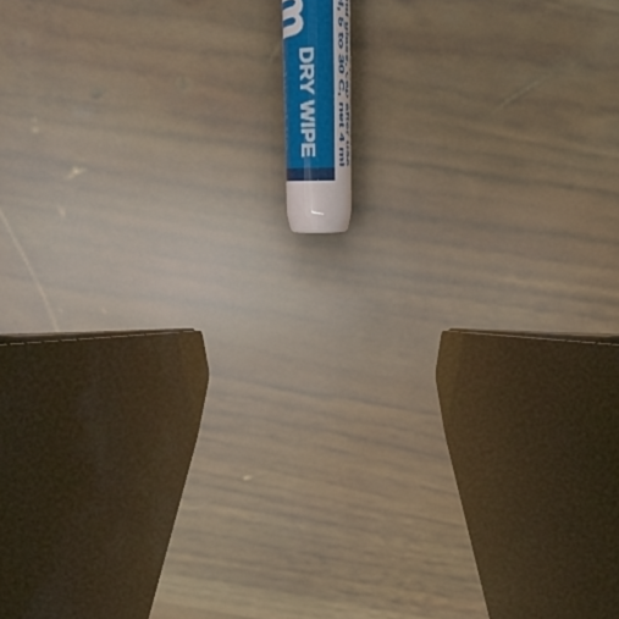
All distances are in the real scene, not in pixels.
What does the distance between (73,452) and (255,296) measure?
0.428 feet

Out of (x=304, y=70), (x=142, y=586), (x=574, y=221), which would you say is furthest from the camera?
(x=574, y=221)

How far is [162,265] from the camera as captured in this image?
0.190 metres

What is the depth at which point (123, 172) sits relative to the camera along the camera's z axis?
18.5cm

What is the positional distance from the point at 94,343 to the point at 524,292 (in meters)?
0.150

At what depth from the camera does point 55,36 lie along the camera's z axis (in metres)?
0.179

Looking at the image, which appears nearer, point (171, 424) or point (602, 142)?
point (171, 424)

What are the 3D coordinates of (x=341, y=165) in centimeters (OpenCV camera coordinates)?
(0.8, -3.8, 16.8)

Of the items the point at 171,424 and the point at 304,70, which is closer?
the point at 171,424

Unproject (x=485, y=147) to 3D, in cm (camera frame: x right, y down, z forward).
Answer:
(5.0, -4.6, 18.0)

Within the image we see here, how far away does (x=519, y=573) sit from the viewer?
0.072 metres

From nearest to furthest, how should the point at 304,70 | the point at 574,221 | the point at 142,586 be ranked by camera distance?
the point at 142,586 → the point at 304,70 → the point at 574,221

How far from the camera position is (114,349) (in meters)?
0.071

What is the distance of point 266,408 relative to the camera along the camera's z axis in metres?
0.198

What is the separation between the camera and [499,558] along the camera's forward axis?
3.13 inches

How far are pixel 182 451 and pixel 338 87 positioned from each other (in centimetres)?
10.4

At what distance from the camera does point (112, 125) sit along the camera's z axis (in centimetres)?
18.3

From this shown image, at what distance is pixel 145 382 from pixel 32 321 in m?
0.129

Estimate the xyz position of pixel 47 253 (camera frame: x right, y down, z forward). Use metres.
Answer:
(-0.077, -0.016, 0.191)

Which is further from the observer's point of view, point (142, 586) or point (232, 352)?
point (232, 352)

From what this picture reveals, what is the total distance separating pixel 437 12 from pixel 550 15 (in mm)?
31

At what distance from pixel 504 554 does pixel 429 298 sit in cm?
11.7

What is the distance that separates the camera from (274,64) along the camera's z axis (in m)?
0.178
